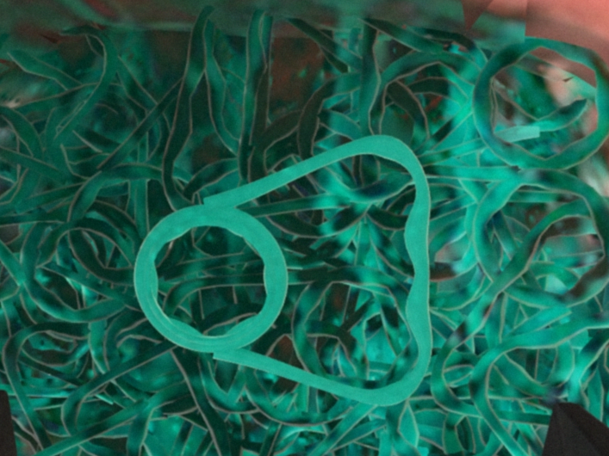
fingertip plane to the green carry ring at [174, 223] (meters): 0.06
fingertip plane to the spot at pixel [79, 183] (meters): 0.10
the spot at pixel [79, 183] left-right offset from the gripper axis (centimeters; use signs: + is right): -6
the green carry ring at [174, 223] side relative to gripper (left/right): left
